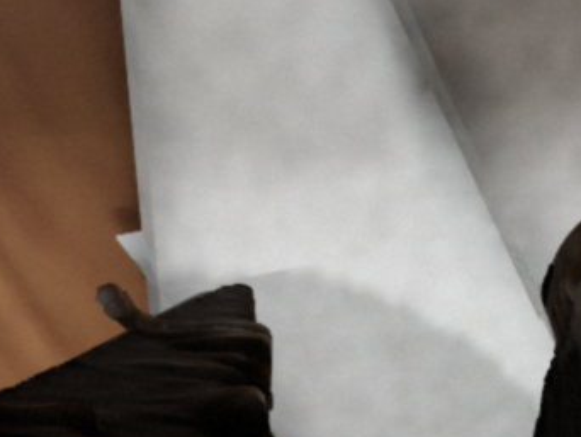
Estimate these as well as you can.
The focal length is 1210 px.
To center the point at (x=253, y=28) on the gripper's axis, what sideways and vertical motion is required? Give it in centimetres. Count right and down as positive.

-0.9, -1.7

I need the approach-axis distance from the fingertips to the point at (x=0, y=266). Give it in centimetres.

3.5

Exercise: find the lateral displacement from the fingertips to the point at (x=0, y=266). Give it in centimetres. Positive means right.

-3.3

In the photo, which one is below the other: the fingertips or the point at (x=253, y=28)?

the fingertips

